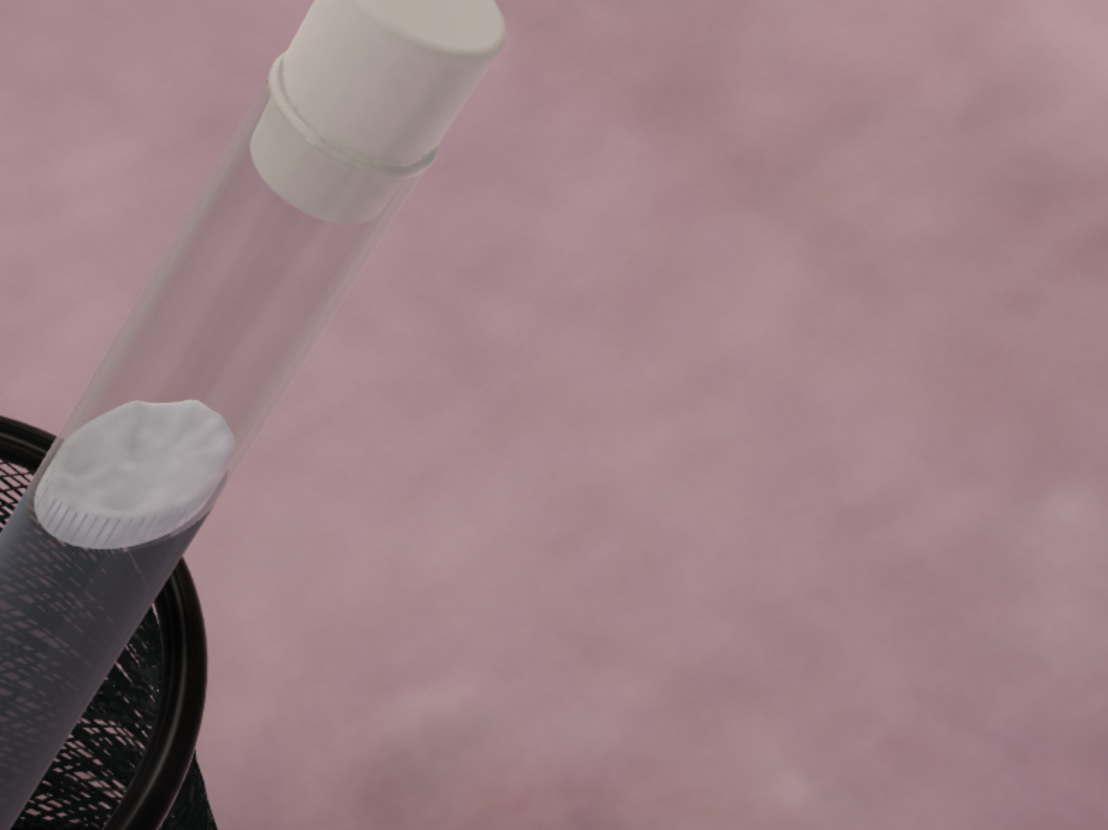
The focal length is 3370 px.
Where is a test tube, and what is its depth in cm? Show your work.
Location: (111, 527)
Edge pixels: (63, 425), (206, 516)
Size in the image = √((206 - 63)² + (516 - 425)²) = 169 px
Actual size ≈ 1.9 cm
Distance from the camera = focal length · actual size / size in the image = 3370 · 1.9 / 169 = 37.9 cm
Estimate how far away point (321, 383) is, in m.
0.548
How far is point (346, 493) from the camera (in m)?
0.532
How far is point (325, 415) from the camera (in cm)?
54.3
